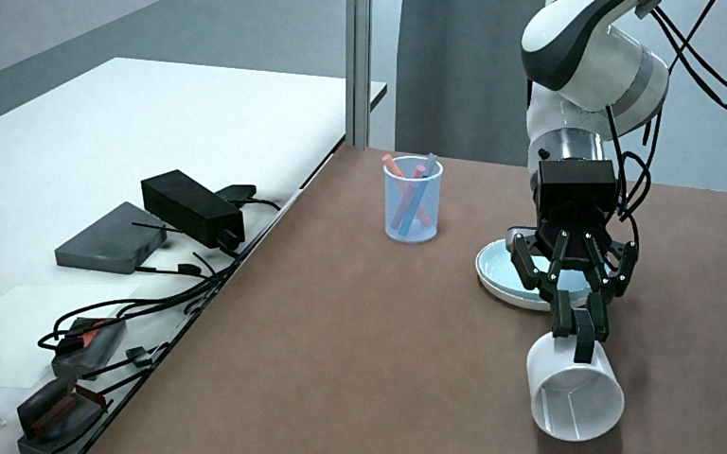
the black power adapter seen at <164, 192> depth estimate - 130 cm
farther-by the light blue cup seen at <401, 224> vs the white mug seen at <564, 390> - 36 cm
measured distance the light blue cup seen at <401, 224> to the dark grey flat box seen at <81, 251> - 48 cm
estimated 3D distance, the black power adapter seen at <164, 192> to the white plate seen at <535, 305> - 61 cm
